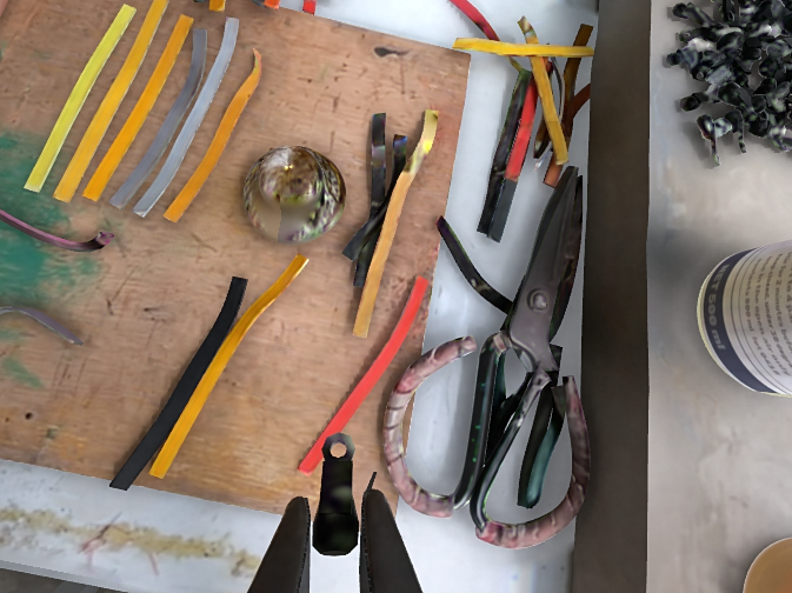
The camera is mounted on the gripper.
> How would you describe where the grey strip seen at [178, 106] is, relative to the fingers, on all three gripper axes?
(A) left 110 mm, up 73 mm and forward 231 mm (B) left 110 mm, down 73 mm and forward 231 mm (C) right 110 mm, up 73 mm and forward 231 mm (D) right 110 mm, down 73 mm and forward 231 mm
A
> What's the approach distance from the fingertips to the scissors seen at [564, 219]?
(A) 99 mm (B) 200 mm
B
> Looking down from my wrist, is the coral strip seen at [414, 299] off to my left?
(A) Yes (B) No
B
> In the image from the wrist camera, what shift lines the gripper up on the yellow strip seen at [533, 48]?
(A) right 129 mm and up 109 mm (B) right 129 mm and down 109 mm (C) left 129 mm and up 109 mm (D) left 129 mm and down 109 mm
A
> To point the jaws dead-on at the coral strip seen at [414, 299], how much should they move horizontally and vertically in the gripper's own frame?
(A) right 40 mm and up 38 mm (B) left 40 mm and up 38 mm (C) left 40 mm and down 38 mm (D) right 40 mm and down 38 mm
D
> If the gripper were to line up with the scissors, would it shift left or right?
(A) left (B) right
B
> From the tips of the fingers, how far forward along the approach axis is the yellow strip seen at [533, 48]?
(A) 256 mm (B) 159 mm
A
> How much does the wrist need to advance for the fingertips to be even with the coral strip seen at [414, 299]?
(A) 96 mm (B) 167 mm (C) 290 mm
B
